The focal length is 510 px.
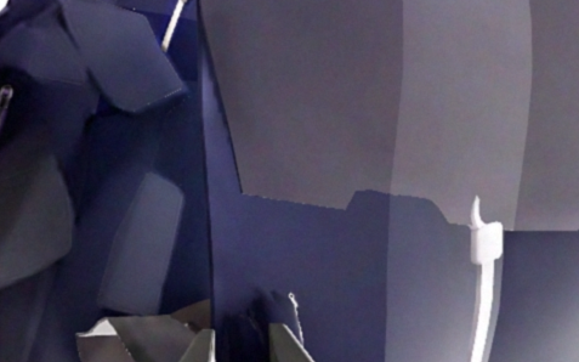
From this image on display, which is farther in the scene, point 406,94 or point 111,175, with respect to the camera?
point 111,175

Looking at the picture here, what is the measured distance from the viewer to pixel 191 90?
48.1 cm

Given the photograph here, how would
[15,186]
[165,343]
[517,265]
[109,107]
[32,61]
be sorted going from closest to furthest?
[517,265], [165,343], [15,186], [32,61], [109,107]

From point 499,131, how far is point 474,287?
0.129ft

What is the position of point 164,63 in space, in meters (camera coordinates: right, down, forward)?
(-0.118, -0.110, 0.473)

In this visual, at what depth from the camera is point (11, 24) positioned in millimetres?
398

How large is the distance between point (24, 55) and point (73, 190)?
11.8 cm

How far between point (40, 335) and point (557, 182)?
0.353 meters

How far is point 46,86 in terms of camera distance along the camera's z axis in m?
0.391

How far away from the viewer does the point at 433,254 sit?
0.407 feet

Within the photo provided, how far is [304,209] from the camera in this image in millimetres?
111

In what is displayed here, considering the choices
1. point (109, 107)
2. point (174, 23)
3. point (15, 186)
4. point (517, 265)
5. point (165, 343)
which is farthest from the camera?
point (174, 23)

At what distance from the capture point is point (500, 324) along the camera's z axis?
144mm

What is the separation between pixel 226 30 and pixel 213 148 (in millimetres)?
25

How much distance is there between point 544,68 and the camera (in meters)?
0.135

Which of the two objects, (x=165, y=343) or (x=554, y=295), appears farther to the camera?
(x=165, y=343)

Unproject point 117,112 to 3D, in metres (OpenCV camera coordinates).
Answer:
(-0.150, -0.059, 0.430)

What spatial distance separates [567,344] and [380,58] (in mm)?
105

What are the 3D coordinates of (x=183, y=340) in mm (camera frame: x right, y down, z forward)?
(-42, 63, 197)

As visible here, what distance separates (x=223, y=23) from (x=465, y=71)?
0.183 ft

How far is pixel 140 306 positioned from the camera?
40.6 centimetres

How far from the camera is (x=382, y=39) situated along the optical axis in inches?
4.30

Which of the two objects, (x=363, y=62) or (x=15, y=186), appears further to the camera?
(x=15, y=186)
